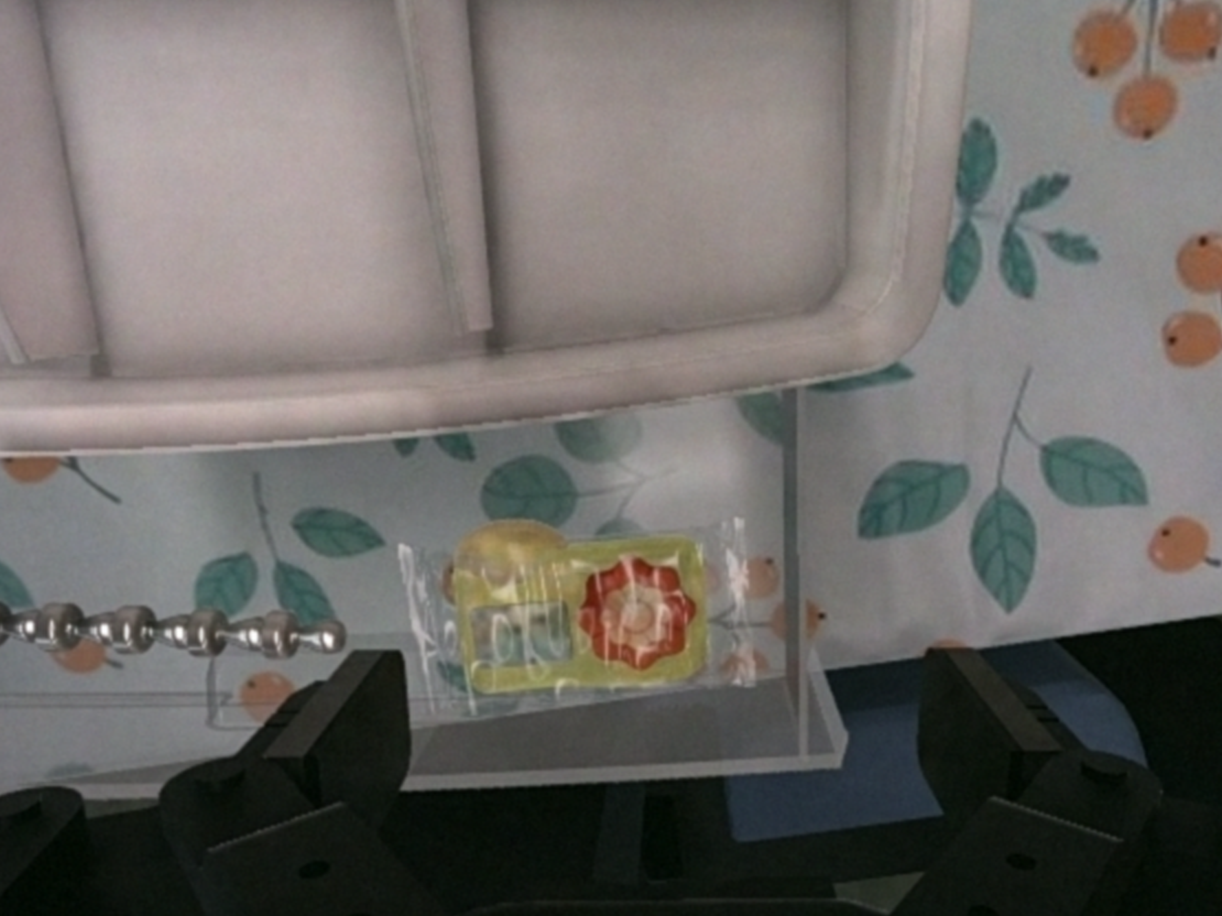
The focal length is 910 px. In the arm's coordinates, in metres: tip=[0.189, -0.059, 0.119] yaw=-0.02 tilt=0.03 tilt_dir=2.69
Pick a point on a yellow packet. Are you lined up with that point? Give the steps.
Yellow packet: at (476, 611)
Going straight down, the gripper lands at: (670, 620)
Offset right in the picture: about -0.040 m
Offset up in the picture: about 0.001 m
Picture right, in the arm's axes = (cos(yaw), sin(yaw)) = (cos(-0.02), sin(-0.02)) = (1.000, -0.020)
Picture up, in the arm's axes = (-sin(yaw), cos(yaw)) = (0.020, 1.000)
Move = offset right * picture right + offset up * picture up = -0.040 * (1.000, -0.020) + 0.001 * (0.020, 1.000) = (-0.040, 0.002) m
New position = tip + move = (0.189, -0.059) + (-0.040, 0.002) = (0.149, -0.057) m
Distance to move = sqrt((-0.040)^2 + 0.002^2) = 0.040 m
Lined up (within 0.02 m)? 0.040 >= 0.02, so no
